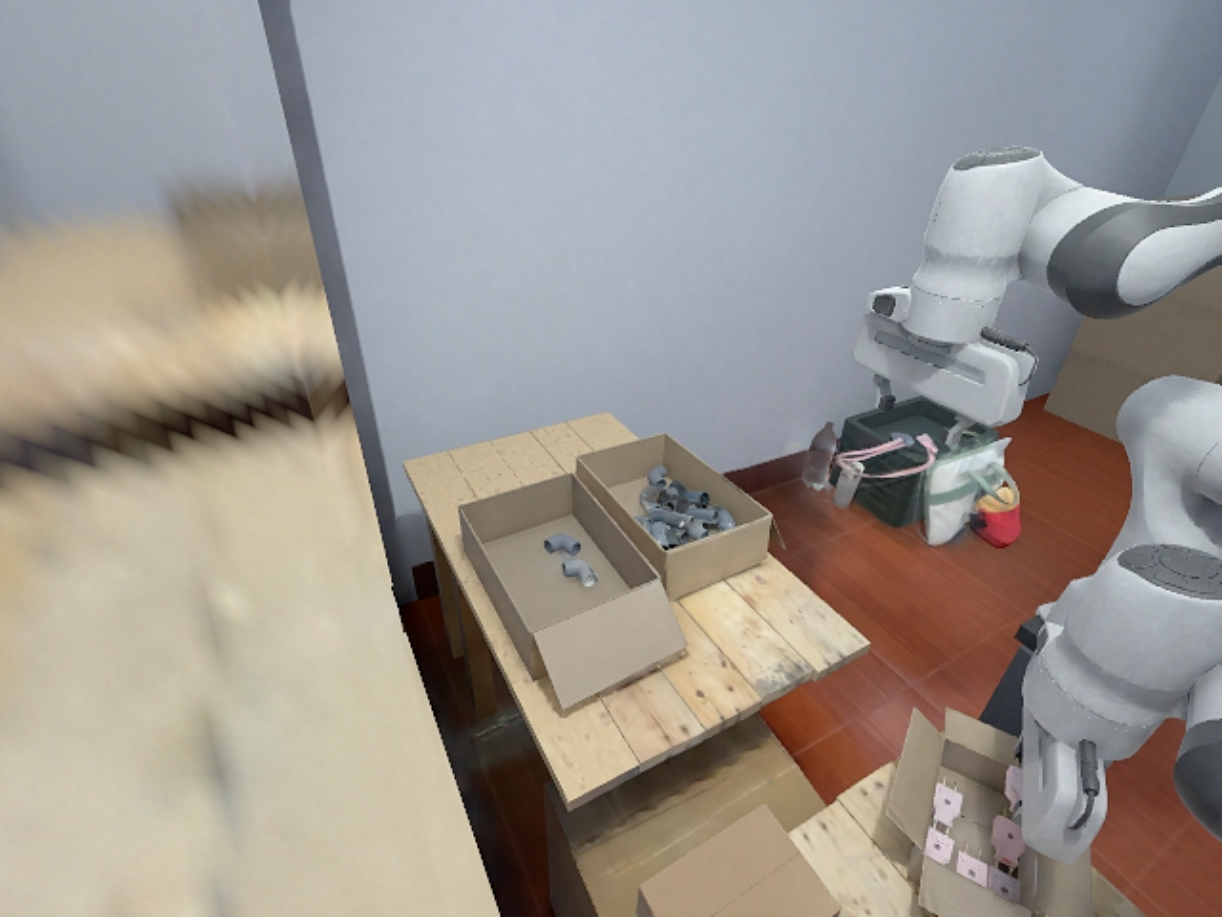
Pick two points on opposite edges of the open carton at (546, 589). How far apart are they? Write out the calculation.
Physical span ≈ 22.3 cm
Edge pixels: (497, 615), (633, 545)
Apparent span = √((633 − 497)² + (615 − 545)²) = 153 px
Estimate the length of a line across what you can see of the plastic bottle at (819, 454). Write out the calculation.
Physical span ≈ 24.5 cm
Edge pixels: (809, 484), (831, 422)
Apparent span = √((831 − 809)² + (484 − 422)²) = 66 px
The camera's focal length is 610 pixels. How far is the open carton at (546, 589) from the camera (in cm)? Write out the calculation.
Depth = focal length × physical span / apparent span = 610 × 22.3 / 153 = 88.9 cm
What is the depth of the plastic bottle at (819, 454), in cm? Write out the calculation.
Depth = focal length × physical span / apparent span = 610 × 24.5 / 66 = 226.4 cm
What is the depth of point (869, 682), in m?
1.508
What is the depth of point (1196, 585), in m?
0.426
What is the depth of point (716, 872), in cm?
53.8
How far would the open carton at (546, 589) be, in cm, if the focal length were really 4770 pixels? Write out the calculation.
Depth = focal length × physical span / apparent span = 4770 × 22.3 / 153 = 695.2 cm
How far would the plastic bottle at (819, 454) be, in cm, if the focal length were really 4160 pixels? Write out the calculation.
Depth = focal length × physical span / apparent span = 4160 × 24.5 / 66 = 1544.2 cm
